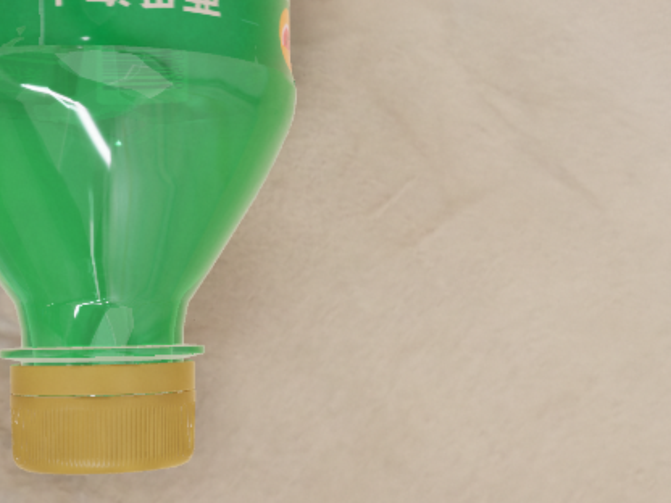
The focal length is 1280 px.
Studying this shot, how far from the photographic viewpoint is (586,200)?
0.799ft

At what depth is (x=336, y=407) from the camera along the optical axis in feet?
0.777

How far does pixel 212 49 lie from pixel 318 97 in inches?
2.34

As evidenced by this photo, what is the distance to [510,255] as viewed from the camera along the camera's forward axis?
242mm

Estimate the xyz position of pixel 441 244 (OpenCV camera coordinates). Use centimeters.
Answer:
(2.0, -0.1, 24.1)

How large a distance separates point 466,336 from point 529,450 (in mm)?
25

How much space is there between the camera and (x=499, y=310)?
0.241 m

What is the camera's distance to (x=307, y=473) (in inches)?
9.28

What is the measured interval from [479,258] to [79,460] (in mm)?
88

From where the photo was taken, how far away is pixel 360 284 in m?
0.239

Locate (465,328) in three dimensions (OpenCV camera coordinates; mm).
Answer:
(25, 14, 240)

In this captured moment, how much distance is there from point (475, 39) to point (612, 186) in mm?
38

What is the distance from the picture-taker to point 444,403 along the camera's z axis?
239 mm

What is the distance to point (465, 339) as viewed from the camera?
240mm

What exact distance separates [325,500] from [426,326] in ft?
0.123

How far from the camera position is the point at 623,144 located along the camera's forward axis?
9.64 inches

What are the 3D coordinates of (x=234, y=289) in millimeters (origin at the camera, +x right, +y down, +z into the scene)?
(-19, 7, 237)
